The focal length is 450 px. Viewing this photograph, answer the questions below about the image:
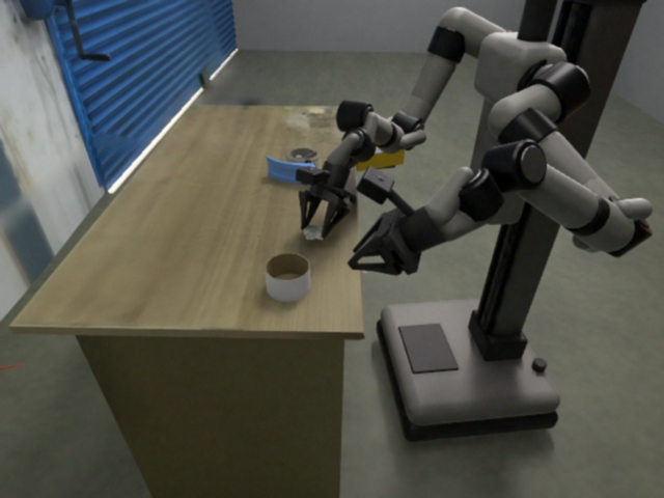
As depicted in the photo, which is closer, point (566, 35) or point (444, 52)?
point (566, 35)

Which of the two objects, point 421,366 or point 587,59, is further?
point 421,366

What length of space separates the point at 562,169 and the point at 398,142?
398mm

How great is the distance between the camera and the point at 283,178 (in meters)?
1.144

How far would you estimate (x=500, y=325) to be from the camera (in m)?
1.371

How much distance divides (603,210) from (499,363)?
2.988ft

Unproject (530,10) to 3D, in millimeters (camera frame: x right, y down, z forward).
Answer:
(393, -472, 882)

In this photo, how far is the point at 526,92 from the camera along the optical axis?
809 mm

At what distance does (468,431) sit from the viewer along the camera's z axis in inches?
53.00

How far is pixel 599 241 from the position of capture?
65.7 cm

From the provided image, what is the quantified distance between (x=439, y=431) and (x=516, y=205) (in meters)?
0.711

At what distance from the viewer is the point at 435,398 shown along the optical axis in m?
1.314

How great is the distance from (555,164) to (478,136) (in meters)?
0.362

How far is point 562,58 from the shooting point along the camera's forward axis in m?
0.865

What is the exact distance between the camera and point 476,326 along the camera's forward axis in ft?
4.814

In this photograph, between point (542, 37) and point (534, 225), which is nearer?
point (542, 37)

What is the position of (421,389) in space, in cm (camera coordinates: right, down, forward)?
(27.0, 42.3, 134.0)
